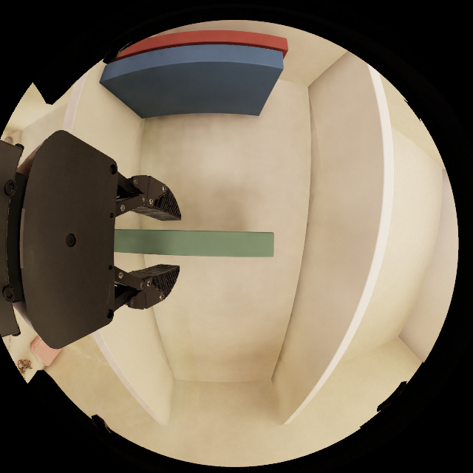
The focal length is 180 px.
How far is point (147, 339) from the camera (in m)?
0.319
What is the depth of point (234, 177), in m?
0.322
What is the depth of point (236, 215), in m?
0.341
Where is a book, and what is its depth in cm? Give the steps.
Position in the image: (187, 246)
Edge pixels: (193, 255), (194, 230)
Size in the image = √((194 - 193)² + (255 - 230)²) = 25 px
True size ≈ 2.5 cm
Distance = focal length × true size / size in the image = 180 × 2.5 / 25 = 18.0 cm
